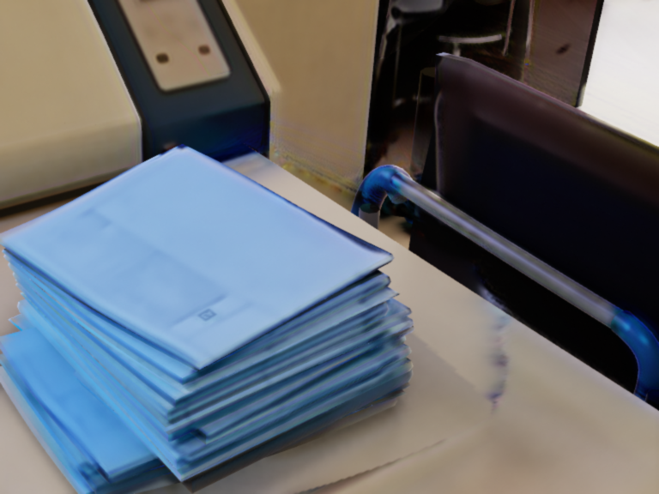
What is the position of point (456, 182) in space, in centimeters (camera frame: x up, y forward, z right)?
(7.3, 118.5, 14.3)

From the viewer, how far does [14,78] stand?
120.7 cm

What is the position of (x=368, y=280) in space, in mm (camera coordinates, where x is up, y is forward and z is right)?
(-27, 861, 32)

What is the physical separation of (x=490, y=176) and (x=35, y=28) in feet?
1.84

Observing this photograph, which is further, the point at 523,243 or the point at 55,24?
the point at 55,24

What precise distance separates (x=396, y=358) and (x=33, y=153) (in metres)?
0.53

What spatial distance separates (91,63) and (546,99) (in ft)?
1.80

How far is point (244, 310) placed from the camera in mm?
818

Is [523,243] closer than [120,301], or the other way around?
[120,301]

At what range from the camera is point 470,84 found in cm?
111.8

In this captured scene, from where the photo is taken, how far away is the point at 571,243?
107.2cm

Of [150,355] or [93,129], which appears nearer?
[150,355]

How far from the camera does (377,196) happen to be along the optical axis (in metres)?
1.28

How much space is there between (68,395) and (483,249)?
1.684 feet

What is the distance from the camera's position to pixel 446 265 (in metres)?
1.24

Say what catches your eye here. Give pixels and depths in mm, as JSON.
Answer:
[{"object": "light blue folder", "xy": [92, 310], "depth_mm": 859}]

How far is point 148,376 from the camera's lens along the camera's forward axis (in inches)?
31.04

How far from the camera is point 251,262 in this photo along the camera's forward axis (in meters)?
0.88
